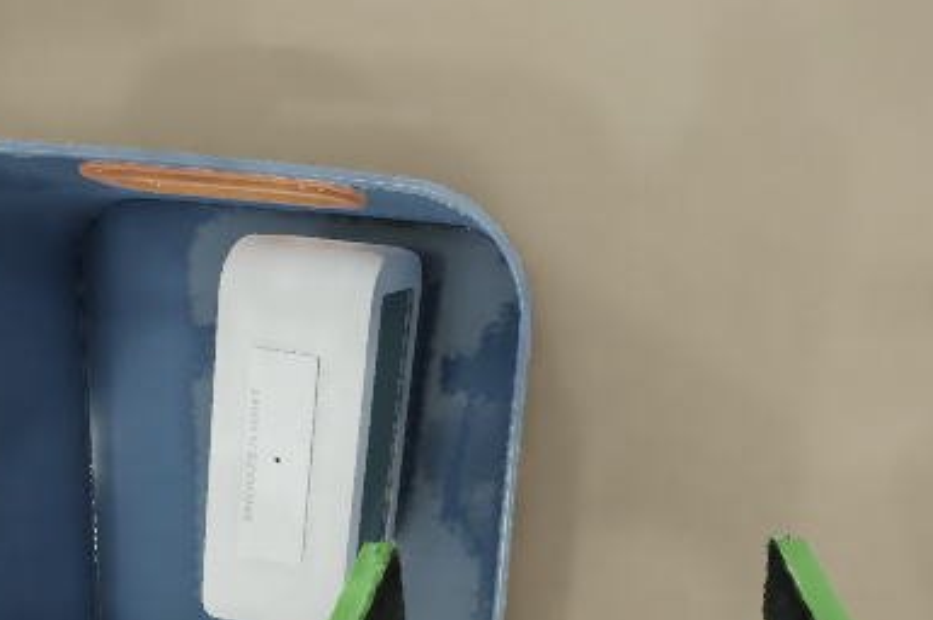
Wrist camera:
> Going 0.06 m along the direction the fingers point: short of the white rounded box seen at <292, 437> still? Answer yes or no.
no
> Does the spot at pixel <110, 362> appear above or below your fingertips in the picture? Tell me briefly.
The spot at pixel <110, 362> appears above the fingertips in the picture.
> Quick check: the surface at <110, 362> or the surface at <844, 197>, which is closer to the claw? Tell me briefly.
The surface at <844, 197> is closer.
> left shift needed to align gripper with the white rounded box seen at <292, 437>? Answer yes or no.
yes
